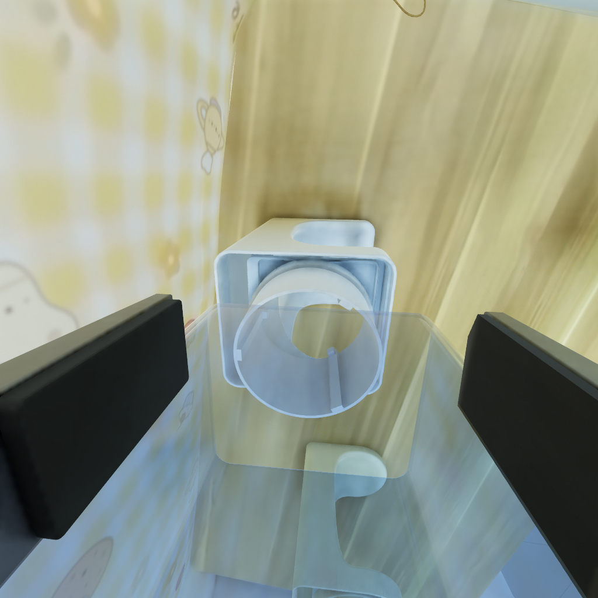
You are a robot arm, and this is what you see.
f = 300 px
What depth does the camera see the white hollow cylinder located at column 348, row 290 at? about 167 millimetres
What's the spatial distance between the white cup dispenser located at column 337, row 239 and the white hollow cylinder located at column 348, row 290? about 203 millimetres
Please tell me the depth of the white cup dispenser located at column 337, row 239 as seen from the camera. about 358 millimetres
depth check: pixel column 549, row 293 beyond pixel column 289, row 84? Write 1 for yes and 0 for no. 1
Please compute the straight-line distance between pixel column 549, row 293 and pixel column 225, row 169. about 423 millimetres
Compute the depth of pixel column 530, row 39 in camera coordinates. about 284 millimetres
